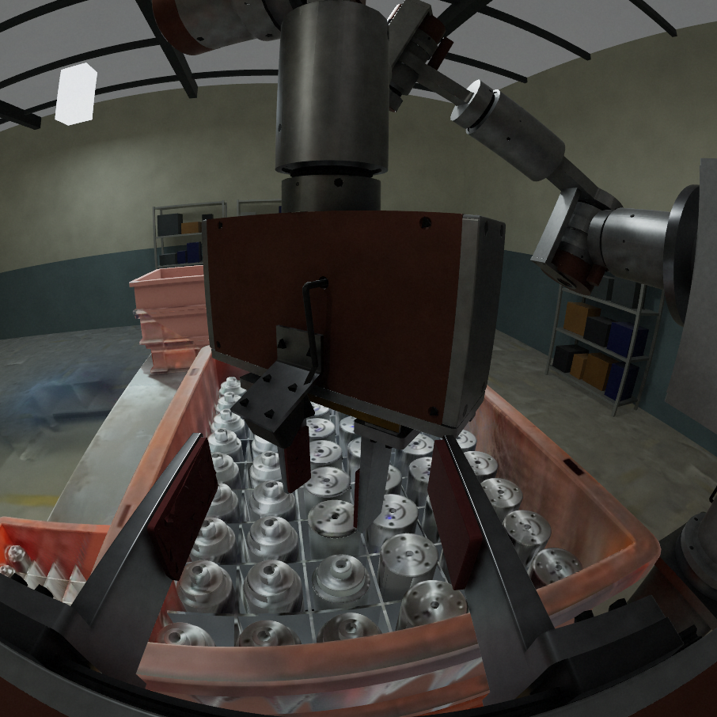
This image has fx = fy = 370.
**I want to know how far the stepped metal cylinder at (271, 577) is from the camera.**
That's 19.4 cm.

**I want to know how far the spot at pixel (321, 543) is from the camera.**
That's 23.6 cm.

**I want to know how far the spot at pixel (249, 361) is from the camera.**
That's 19.0 cm.

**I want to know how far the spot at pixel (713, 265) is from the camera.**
That's 22.7 cm.

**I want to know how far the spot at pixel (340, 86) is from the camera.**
That's 11.9 cm.

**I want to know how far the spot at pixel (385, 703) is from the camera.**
That's 16.6 cm.

